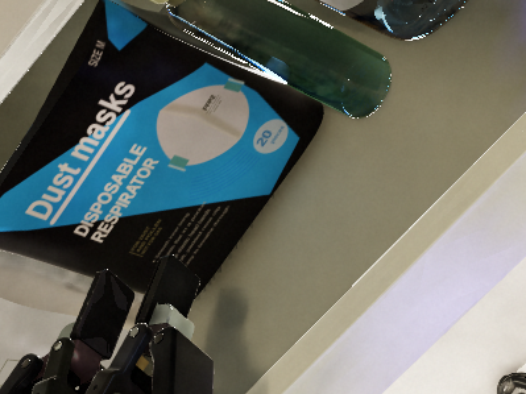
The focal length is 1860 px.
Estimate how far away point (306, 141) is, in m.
1.007
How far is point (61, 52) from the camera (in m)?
1.161
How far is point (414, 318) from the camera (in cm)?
95.5
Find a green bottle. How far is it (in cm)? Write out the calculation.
Pixel: (339, 74)
Endpoints: (263, 73), (297, 8)
Apparent span = sqrt((297 - 263)^2 + (73 - 8)^2) = 73 px
True span: about 3.7 cm
Depth = focal length * true span / apparent span = 1860 * 3.7 / 73 = 94.3 cm
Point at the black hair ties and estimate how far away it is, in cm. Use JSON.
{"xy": [521, 381], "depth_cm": 151.1}
